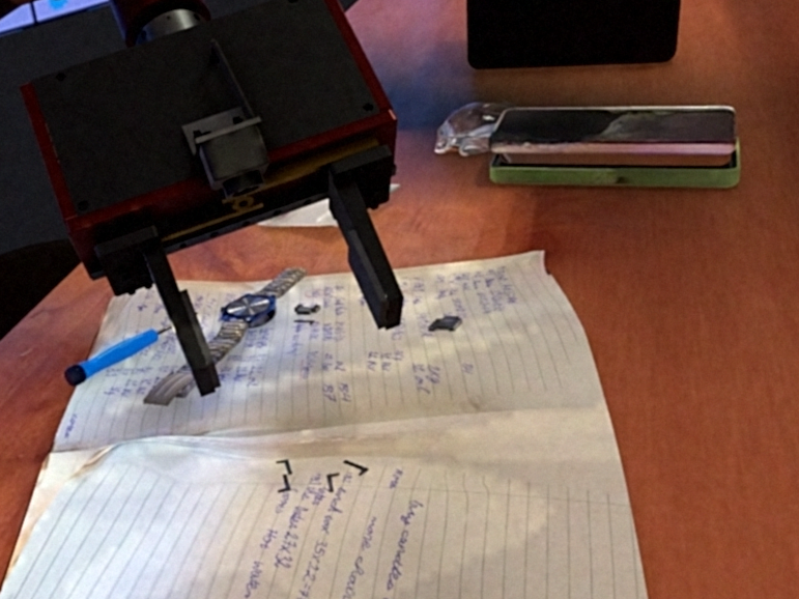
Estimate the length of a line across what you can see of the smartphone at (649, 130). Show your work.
True span ≈ 15.9 cm
Opposite edges: (493, 130), (736, 130)
Span in the image = 736 − 493 = 243 px
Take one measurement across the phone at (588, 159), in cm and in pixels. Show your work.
True span ≈ 14.8 cm
Opposite edges: (499, 159), (730, 159)
Span in the image = 730 − 499 = 231 px
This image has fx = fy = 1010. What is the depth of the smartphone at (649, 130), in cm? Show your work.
Distance from the camera = focal length × true span ÷ span in the image = 1010 × 15.9 ÷ 243 = 66.1 cm
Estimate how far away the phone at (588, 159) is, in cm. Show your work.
Distance from the camera = focal length × true span ÷ span in the image = 1010 × 14.8 ÷ 231 = 64.7 cm
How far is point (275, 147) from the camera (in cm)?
43.0
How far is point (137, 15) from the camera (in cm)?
46.9
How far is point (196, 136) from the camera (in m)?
0.429
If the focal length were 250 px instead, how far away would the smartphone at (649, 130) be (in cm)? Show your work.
Distance from the camera = focal length × true span ÷ span in the image = 250 × 15.9 ÷ 243 = 16.4 cm
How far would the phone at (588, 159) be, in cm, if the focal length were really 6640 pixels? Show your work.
Distance from the camera = focal length × true span ÷ span in the image = 6640 × 14.8 ÷ 231 = 425.4 cm
